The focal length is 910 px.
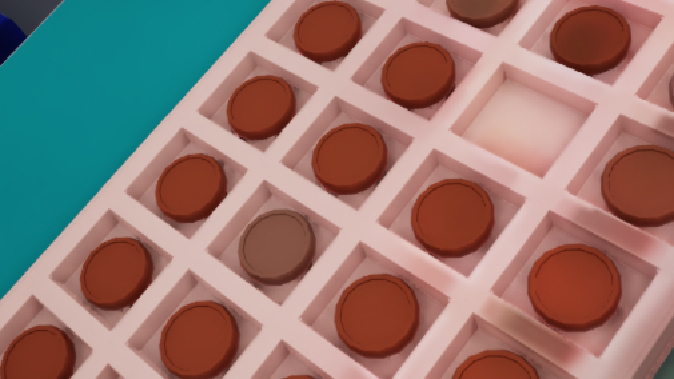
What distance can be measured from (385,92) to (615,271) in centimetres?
17.5

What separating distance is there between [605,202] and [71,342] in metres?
0.31

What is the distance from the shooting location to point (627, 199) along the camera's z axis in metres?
0.46

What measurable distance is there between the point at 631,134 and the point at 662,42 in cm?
5.5

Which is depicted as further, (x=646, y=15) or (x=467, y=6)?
(x=467, y=6)

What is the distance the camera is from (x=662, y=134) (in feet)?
1.54

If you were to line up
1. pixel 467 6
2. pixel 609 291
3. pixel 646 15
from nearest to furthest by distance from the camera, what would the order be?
pixel 609 291 < pixel 646 15 < pixel 467 6

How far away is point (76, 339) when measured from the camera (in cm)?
52.7

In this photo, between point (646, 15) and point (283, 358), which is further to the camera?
point (646, 15)

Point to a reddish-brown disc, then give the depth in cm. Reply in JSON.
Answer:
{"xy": [559, 275], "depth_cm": 45.2}

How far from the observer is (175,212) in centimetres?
53.9

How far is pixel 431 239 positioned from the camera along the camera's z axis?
48.2cm

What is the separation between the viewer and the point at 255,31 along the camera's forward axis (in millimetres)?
589

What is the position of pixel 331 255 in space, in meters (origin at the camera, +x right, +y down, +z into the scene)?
(-0.003, 0.036, 0.489)

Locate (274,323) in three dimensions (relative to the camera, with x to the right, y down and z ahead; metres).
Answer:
(-0.033, 0.071, 0.479)

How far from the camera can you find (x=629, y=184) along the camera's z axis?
0.47 metres

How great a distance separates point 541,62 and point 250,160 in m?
0.18

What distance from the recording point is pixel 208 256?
1.681 ft
